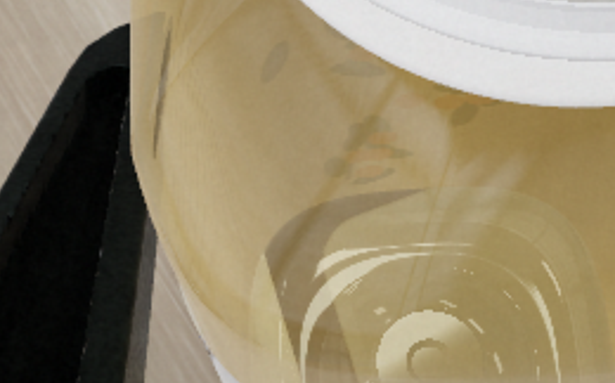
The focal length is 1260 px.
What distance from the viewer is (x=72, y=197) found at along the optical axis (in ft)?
0.34

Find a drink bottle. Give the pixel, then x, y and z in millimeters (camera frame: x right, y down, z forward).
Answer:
[306,166], at (0, -2, 78)

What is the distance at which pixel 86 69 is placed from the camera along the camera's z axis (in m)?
0.11

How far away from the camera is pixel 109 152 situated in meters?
0.11

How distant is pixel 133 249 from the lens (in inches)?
3.75

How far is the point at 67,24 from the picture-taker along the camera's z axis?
1.138ft
